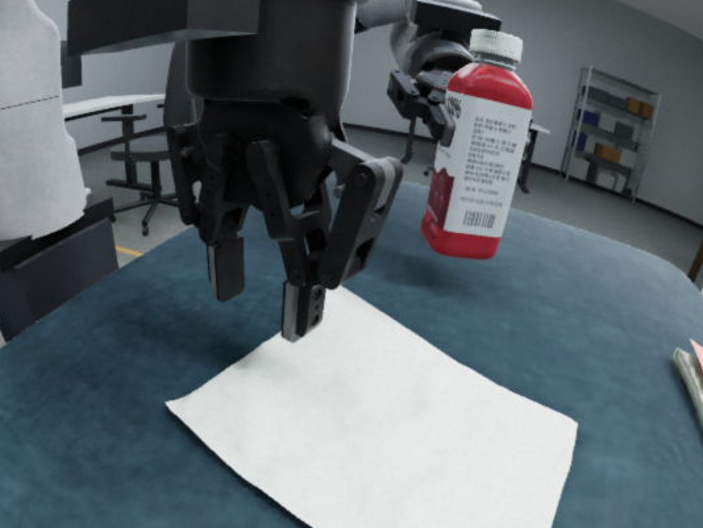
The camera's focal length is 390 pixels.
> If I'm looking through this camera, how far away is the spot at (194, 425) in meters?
~0.177 m
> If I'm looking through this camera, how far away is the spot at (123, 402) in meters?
~0.188 m
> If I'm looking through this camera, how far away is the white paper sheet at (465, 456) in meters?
~0.189 m
